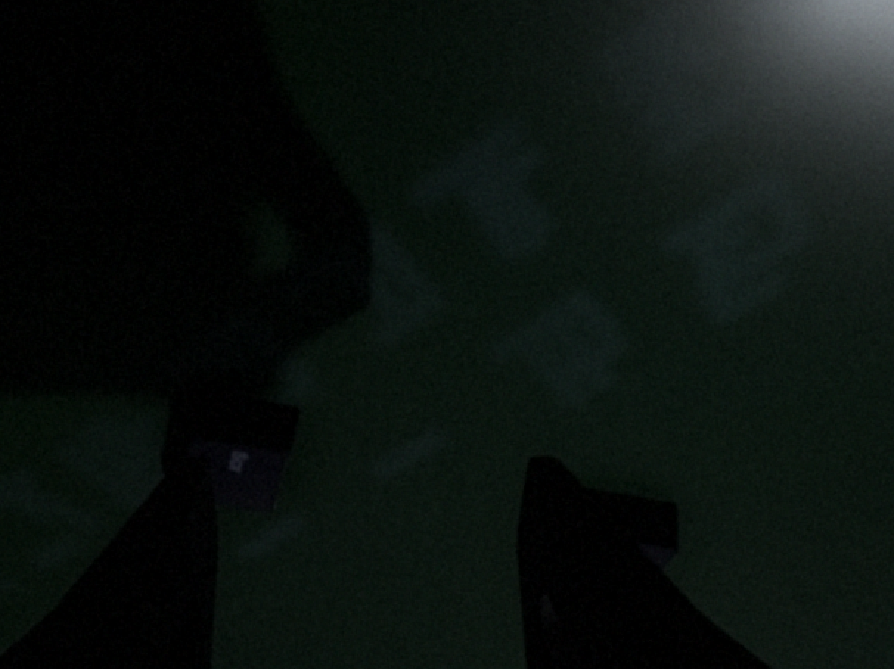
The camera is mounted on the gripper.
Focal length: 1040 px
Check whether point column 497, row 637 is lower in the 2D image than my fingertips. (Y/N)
Y
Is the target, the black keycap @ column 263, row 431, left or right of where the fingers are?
left
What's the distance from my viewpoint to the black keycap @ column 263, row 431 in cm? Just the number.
15.3
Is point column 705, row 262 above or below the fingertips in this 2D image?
above
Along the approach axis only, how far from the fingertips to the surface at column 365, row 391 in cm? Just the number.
3.7
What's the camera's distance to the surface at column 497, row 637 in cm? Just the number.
18.7
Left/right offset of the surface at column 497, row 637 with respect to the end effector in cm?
2.4 right
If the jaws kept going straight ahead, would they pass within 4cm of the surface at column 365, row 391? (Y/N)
Y
